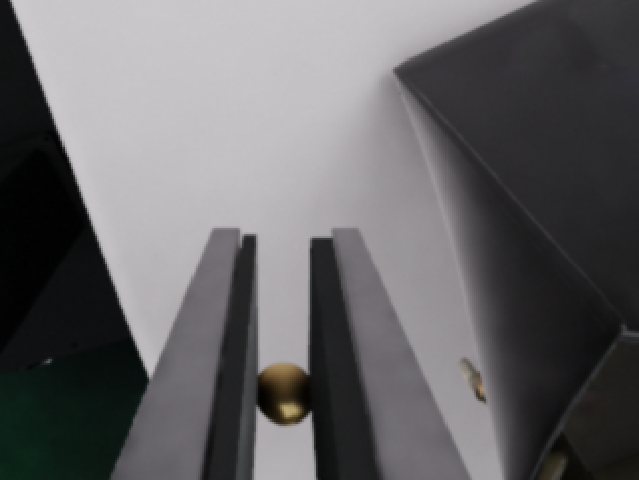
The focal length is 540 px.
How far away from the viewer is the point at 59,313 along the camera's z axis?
34.18 inches

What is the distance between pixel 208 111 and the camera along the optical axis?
21.3 centimetres

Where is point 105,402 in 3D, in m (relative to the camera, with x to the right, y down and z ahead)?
(-0.510, 0.349, 1.356)

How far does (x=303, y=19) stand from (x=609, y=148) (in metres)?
0.115

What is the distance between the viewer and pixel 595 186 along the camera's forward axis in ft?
0.433

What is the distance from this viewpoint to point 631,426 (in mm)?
312

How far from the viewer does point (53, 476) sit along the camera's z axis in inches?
58.09

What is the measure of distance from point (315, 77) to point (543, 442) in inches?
5.59

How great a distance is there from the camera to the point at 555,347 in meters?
0.117

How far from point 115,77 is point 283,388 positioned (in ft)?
0.543

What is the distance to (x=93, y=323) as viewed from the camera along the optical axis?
883mm

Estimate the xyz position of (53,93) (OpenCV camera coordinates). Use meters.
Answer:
(-0.110, -0.061, 0.205)

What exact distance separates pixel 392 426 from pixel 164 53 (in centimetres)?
18.6

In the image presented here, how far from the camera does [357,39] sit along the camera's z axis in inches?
7.92

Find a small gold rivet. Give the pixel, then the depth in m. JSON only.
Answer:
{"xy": [293, 382], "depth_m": 0.085}

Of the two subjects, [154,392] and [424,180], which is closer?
[154,392]
